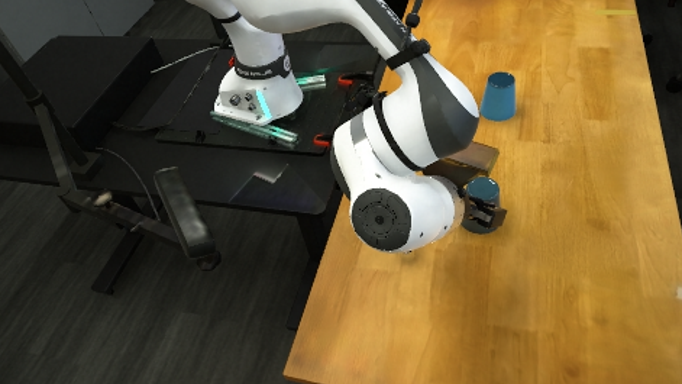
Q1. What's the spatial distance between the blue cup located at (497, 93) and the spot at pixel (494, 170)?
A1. 17.1 cm

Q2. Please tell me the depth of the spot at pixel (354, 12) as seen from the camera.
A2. 53.5 cm

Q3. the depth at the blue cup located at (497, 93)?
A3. 103.9 cm

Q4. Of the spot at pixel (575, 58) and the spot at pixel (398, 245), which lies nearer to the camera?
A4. the spot at pixel (398, 245)

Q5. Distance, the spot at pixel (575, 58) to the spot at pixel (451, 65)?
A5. 29.0 cm

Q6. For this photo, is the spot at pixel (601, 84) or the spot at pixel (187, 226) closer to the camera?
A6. the spot at pixel (187, 226)

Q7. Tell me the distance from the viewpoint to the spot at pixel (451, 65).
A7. 123.7 cm

